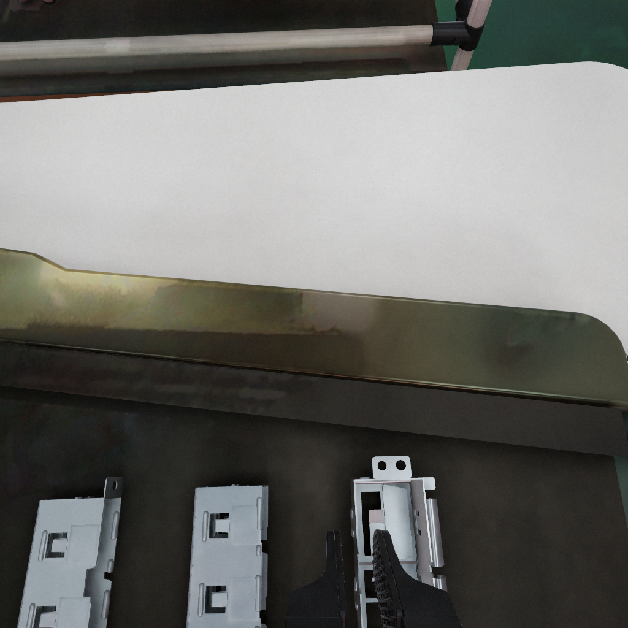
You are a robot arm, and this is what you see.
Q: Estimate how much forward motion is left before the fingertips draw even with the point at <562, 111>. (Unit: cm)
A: 19.3 centimetres
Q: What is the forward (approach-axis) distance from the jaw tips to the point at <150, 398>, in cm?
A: 4.7 centimetres
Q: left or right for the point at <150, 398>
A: left
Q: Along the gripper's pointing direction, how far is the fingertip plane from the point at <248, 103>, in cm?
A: 20.1 centimetres
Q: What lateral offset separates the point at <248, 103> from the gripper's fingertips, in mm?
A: left 63 millimetres
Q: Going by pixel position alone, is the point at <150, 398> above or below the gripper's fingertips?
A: above
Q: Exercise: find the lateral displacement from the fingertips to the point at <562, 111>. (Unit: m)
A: right 0.165 metres
